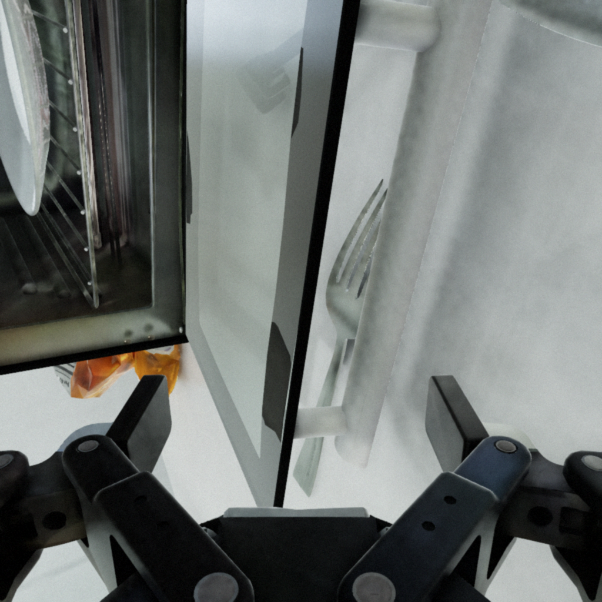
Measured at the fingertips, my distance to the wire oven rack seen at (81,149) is 8 in.
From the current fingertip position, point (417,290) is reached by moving 2 in right, 1 in up and 2 in forward.
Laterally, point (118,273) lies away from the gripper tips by 5 in left.
